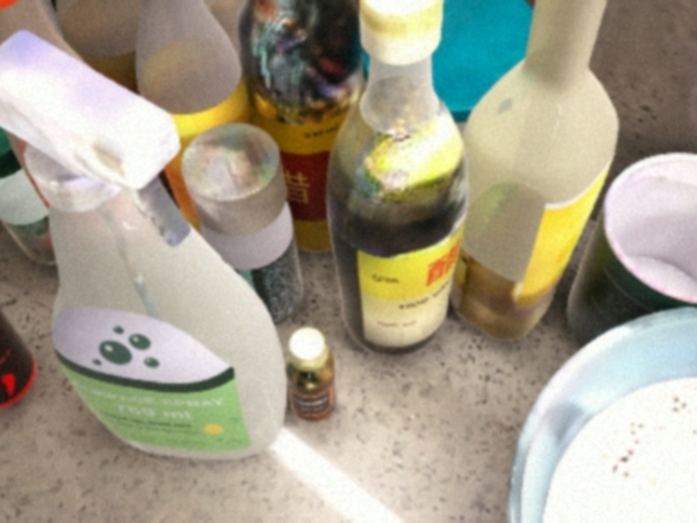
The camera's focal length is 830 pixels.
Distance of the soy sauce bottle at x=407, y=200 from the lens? 14.3 inches
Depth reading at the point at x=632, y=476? 16.8 inches
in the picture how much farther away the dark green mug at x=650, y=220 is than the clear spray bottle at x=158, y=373 4.7 inches
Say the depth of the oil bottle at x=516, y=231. 15.7 inches
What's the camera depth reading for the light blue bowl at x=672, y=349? 16.4 inches
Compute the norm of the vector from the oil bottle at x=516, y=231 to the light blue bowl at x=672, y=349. 4.0 inches
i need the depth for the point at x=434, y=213 14.7 inches
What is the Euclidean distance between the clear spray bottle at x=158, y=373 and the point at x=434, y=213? 5.6 inches
